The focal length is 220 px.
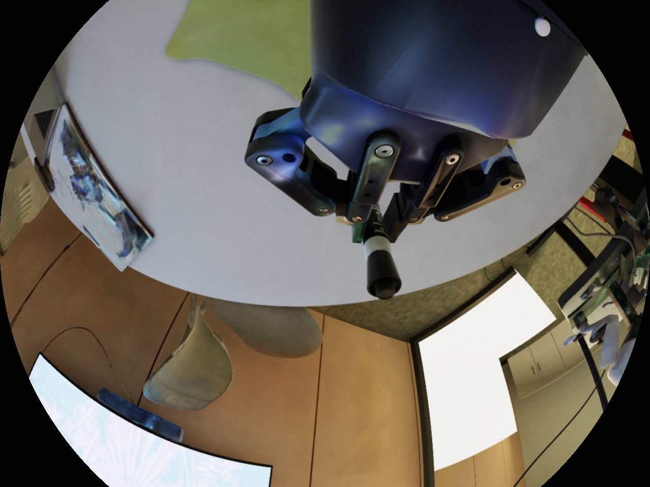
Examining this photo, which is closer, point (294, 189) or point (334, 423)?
point (294, 189)

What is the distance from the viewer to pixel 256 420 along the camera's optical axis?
2.733 feet

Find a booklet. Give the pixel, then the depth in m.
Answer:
(87, 178), 0.203 m

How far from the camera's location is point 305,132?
77 mm

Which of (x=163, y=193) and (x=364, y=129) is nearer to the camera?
(x=364, y=129)

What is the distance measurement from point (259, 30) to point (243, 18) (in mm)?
22

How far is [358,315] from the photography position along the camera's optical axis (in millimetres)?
1571

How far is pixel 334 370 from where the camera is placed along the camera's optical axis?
4.203 ft

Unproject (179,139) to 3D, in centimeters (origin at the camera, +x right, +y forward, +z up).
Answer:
(-15.7, 18.9, 11.2)

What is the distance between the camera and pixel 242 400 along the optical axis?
87.6 cm

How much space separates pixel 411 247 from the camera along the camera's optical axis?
26.1 centimetres

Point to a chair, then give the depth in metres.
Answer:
(190, 387), 0.689 metres

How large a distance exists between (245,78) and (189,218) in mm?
184

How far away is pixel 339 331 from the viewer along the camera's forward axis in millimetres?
1541

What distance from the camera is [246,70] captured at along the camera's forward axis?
0.147 meters

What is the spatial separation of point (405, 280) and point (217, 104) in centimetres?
31.1

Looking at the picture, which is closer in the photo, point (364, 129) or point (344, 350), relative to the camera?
point (364, 129)

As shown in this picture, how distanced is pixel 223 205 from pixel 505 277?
67.17 inches

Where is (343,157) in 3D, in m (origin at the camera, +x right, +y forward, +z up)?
(0.007, 0.082, 0.033)
